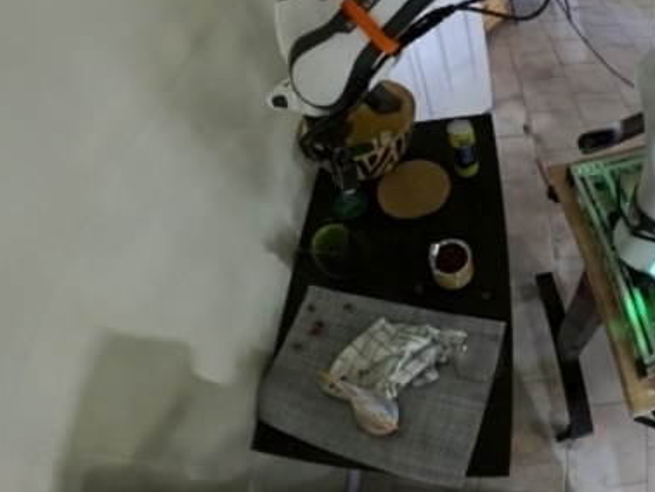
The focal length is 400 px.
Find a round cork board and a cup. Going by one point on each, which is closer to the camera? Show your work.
Round cork board: at (402, 187), depth ≈ 98.2 cm
Cup: at (347, 265), depth ≈ 82.4 cm
Comparison: 82.4 < 98.2
Answer: cup
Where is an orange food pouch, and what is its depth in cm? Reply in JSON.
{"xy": [380, 409], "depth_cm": 56.3}
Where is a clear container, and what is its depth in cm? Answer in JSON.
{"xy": [475, 356], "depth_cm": 68.4}
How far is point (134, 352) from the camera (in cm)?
48.4
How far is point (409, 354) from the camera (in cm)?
67.0
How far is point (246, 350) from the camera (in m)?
0.743
